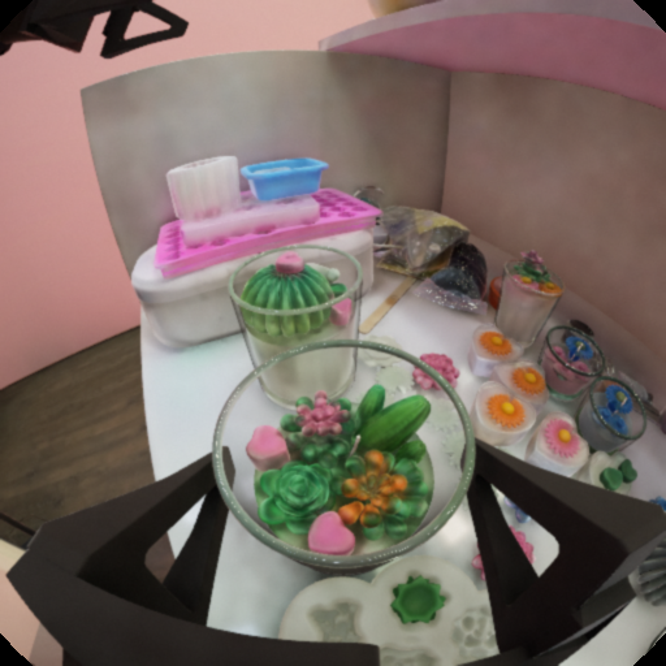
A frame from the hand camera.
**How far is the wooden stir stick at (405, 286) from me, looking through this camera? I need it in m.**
roughly 0.320 m

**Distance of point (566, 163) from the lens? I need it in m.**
roughly 0.256 m

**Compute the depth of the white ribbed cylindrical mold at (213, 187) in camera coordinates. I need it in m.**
roughly 0.221 m

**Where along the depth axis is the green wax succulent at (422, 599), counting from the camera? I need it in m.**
roughly 0.098 m

